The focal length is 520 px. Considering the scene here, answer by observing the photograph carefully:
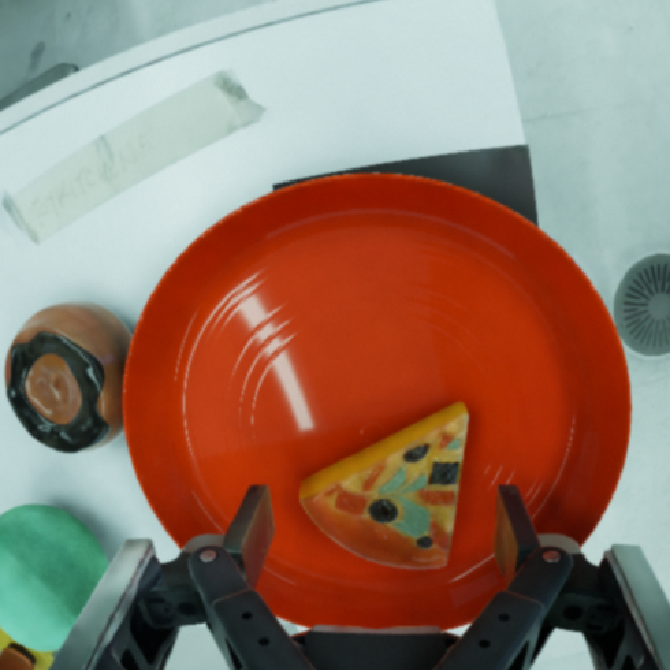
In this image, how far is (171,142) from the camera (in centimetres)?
16.9

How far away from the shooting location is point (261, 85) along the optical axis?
6.34 inches

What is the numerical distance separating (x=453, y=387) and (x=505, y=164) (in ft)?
0.261

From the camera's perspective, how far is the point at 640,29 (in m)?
0.791

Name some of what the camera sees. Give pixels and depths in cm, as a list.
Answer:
- orange pizza slice toy (345, 499): 17.7 cm
- brown round donut toy (47, 395): 17.9 cm

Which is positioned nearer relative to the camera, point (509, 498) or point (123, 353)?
point (509, 498)

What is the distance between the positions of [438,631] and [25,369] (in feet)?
0.546

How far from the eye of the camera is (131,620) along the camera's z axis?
0.122 m

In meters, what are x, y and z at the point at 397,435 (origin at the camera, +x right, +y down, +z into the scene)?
(0.022, 0.036, 0.181)

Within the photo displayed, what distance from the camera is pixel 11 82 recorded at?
0.964m

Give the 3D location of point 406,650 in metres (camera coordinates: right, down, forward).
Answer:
(0.014, 0.068, 0.096)

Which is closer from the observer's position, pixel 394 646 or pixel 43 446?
pixel 394 646

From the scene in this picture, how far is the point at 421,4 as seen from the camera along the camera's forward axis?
5.81 inches

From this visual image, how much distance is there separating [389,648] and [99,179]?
17.9 cm

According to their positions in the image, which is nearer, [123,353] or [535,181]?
[123,353]

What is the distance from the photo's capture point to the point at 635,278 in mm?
932

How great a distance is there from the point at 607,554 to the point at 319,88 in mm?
167

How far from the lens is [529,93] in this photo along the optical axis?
0.866 meters
